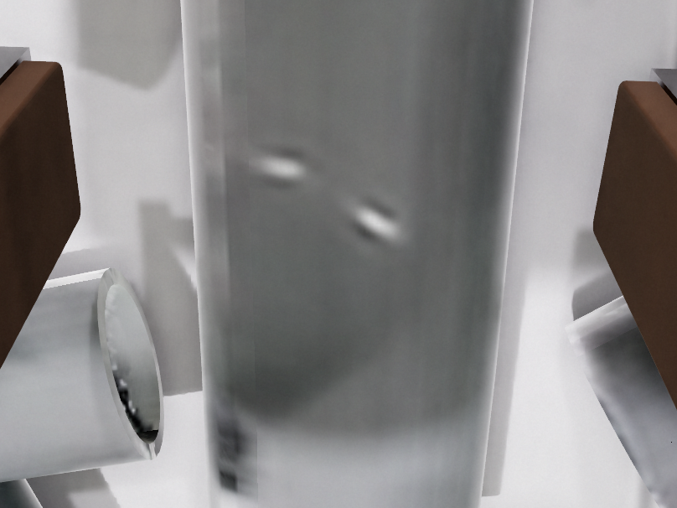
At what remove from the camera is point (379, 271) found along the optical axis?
81 mm

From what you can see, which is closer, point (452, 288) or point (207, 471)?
point (452, 288)

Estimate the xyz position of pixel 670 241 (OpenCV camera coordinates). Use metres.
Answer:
(0.024, -0.001, 0.065)

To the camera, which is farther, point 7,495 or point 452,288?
point 7,495

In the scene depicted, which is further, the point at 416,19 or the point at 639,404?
the point at 639,404

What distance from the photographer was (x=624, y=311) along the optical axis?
4.19 inches

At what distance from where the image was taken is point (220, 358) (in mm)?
93

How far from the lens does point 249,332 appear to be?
0.088 meters

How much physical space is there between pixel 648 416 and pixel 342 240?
0.043 meters

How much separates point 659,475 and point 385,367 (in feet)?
0.118

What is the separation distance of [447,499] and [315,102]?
47mm

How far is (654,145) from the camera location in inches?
2.72

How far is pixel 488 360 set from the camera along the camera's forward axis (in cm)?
9.5

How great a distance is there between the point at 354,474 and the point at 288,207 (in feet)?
0.095

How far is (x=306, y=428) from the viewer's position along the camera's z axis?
0.089m

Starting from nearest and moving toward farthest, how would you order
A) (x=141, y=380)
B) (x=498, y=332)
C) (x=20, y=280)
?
(x=20, y=280) < (x=498, y=332) < (x=141, y=380)

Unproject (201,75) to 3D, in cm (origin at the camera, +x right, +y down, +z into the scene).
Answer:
(-1.2, -1.6, 8.1)

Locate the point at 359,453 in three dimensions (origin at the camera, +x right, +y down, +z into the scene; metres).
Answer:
(0.002, 0.019, 0.090)

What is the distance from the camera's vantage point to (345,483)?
0.300 ft

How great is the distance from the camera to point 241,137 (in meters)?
0.079

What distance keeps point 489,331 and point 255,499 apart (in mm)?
30

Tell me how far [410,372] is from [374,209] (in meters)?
0.018

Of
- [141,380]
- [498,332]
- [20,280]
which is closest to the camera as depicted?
[20,280]
